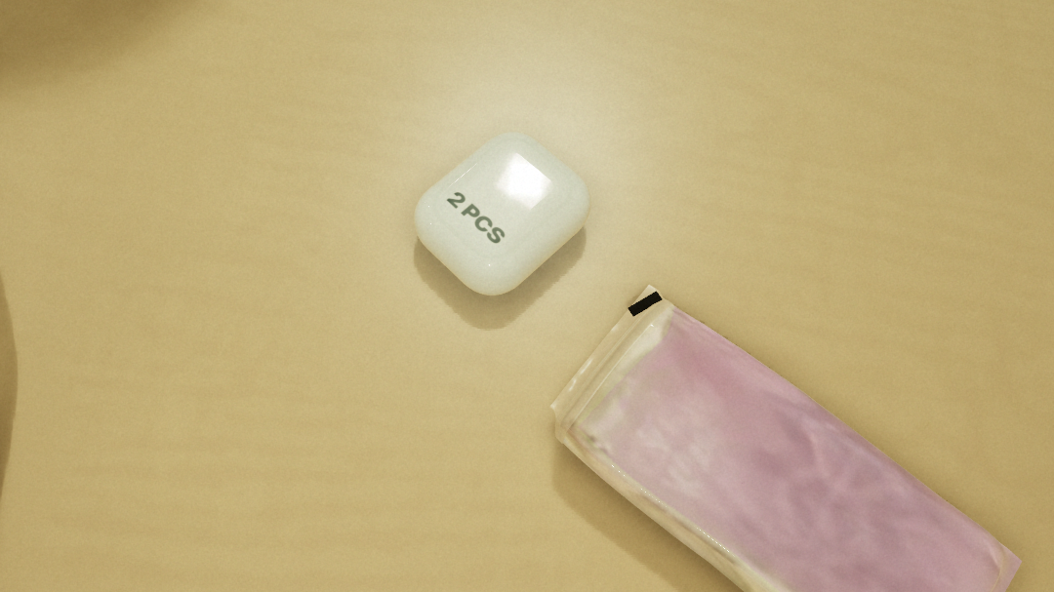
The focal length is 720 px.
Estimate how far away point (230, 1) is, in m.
0.29
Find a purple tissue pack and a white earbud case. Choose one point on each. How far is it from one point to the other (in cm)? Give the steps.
Purple tissue pack: at (728, 496), depth ~ 19.3 cm
White earbud case: at (500, 208), depth ~ 22.9 cm
Offset in the image plane ~ 10.1 cm
Depth offset = 22.9 - 19.3 = 3.6 cm
Total distance = sqrt(offset in the image plane**2 + depth offset**2) = sqrt(10.1**2 + 3.6**2) = 10.7 cm
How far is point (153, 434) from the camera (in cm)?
22.6
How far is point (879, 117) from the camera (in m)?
0.26
